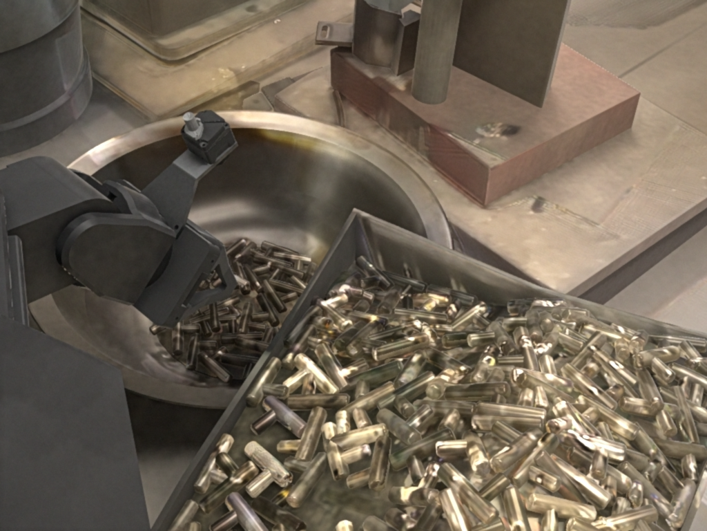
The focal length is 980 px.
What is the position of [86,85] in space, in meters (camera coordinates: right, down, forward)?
(-0.380, -0.256, 1.390)

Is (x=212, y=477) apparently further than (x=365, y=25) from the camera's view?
No

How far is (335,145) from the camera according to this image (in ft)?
3.957

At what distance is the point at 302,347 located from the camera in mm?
799

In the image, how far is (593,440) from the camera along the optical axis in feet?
2.160

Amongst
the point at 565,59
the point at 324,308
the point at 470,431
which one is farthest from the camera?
the point at 565,59

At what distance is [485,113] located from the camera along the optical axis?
117.6cm

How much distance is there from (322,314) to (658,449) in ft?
0.965

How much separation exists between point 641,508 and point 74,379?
38.8cm

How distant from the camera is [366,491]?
68.1 centimetres

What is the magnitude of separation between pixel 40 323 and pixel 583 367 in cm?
52.9

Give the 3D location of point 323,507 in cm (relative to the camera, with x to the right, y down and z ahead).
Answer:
(-2.1, 16.9, 68.3)

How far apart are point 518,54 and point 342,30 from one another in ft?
0.751

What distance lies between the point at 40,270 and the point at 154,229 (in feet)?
0.248

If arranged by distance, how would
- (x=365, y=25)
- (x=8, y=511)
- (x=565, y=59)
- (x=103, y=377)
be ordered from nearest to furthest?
(x=8, y=511)
(x=103, y=377)
(x=365, y=25)
(x=565, y=59)

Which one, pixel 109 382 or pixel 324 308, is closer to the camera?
pixel 109 382

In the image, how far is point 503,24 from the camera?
116.0cm

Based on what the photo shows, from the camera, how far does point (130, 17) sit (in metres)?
1.459

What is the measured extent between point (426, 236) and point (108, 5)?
2.306 ft

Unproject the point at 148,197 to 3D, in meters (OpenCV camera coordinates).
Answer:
(-0.140, -0.047, 0.669)

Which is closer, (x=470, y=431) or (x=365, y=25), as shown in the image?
(x=470, y=431)

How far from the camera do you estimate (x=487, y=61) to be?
3.957 feet

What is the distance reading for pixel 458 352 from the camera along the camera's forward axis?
0.777 meters
